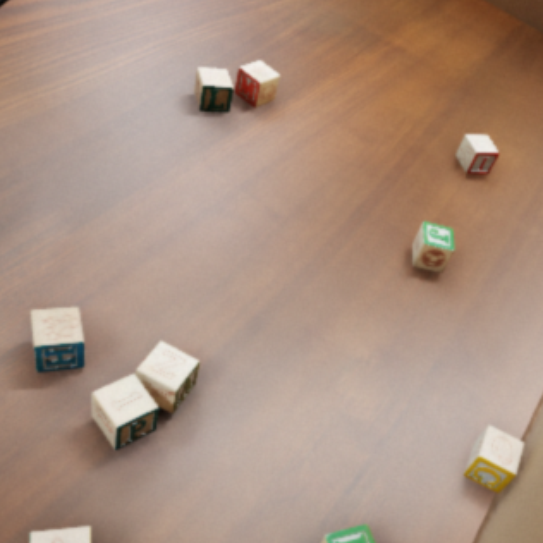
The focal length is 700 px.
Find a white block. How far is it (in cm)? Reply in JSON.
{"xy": [473, 155], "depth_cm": 74.5}
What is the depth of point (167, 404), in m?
0.471
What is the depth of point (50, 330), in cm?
45.5
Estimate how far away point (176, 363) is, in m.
0.468
